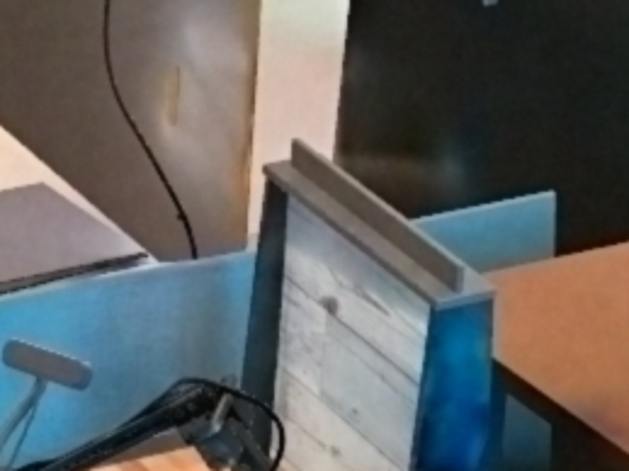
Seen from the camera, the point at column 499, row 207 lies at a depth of 4.6 meters.
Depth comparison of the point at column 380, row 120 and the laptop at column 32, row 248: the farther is the point at column 380, row 120.
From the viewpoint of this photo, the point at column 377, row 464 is 4.2 meters away.
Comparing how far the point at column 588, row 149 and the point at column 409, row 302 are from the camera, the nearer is the point at column 409, row 302.
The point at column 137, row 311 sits 4.4 meters from the camera.
